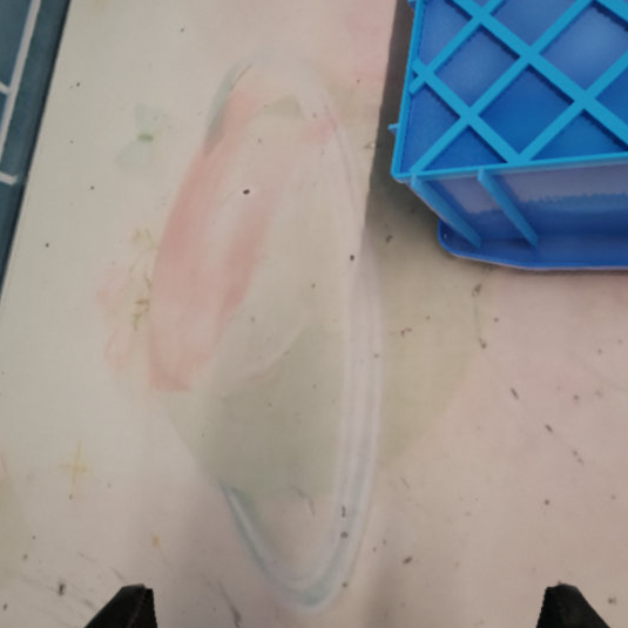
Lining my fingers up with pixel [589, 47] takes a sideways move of 70mm right.
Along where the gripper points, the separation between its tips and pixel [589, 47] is 135mm.
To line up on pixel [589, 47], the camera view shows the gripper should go up.
